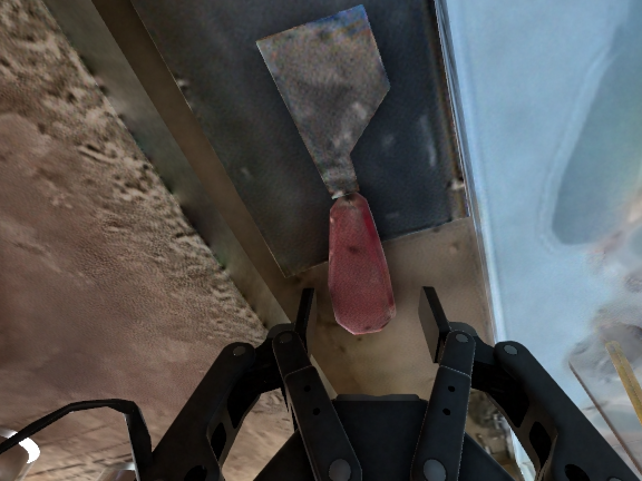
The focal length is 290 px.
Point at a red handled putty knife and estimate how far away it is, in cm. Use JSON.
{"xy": [330, 113], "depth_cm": 11.1}
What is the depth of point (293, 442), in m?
0.089
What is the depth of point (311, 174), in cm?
13.8
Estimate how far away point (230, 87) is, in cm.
12.0
